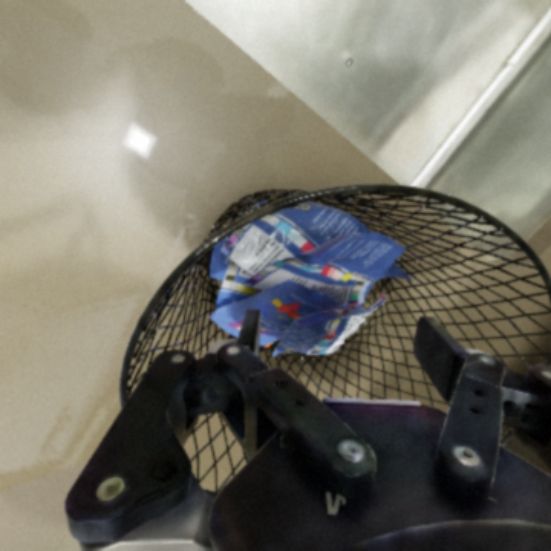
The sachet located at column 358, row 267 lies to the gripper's right.
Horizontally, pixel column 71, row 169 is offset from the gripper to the left.
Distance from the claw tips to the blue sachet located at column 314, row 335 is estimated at 4 cm.
